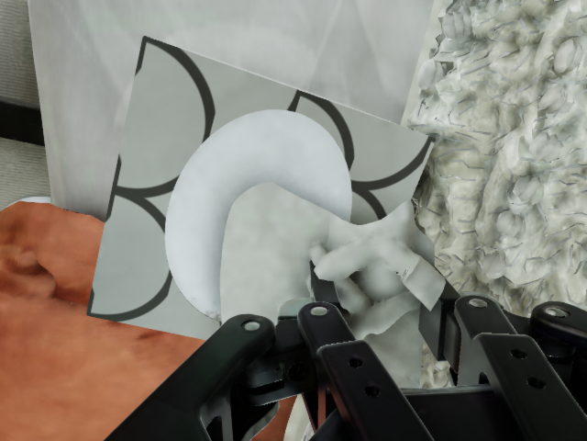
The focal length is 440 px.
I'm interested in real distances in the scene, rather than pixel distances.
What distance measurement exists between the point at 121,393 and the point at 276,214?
0.703 feet

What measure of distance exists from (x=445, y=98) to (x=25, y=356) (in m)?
0.308

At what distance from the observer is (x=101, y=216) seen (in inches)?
12.54

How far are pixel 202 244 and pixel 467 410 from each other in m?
0.118

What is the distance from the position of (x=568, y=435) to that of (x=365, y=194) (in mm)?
114

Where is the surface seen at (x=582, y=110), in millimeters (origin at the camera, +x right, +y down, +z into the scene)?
(111, -42, 169)

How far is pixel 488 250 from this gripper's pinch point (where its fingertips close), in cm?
6.4

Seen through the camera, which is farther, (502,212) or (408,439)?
(502,212)

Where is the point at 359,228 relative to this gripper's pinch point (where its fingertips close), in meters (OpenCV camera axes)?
(-0.005, -0.020, -0.017)

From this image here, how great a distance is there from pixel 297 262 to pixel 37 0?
275mm

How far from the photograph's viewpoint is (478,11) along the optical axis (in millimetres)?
176

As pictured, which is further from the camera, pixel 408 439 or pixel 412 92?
pixel 412 92

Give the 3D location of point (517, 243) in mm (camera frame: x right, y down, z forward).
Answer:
(96, 10, 187)

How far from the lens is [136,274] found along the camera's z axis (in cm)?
17.3

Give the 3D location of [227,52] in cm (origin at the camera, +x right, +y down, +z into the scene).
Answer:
(-4.3, -10.8, 28.4)

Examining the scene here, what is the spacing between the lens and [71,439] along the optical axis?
304mm

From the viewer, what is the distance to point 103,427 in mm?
302

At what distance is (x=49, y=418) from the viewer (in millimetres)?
303

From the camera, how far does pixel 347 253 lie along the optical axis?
0.471ft

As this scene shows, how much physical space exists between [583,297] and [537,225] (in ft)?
0.126

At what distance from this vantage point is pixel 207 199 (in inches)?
6.73

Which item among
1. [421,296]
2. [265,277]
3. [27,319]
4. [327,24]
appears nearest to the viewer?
[421,296]

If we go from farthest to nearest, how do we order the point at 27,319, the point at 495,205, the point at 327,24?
the point at 27,319 > the point at 327,24 > the point at 495,205

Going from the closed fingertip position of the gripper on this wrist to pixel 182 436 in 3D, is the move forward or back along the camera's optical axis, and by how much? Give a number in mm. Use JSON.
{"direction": "back", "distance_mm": 90}

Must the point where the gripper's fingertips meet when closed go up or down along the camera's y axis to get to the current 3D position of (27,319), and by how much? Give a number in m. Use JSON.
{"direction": "down", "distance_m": 0.044}

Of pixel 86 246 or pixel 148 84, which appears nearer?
pixel 148 84

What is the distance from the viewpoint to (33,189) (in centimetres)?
96.6
